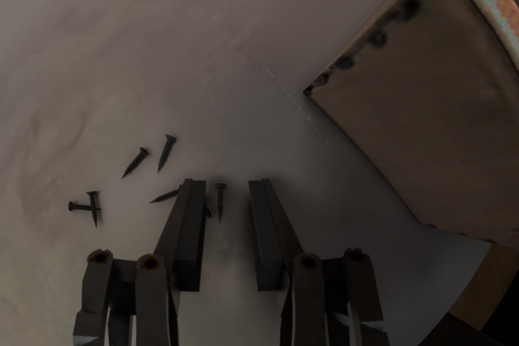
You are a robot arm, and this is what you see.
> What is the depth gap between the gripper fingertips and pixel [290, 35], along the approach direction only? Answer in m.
0.069 m
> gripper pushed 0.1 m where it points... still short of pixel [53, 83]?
no
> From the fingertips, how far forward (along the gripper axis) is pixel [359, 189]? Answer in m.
0.020 m
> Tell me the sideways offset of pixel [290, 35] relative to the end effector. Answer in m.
right by 0.048 m
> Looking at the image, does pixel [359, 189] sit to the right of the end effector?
yes
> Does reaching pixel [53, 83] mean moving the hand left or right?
left
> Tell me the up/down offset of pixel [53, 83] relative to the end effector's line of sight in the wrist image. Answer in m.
up by 0.066 m
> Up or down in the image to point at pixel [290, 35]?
up
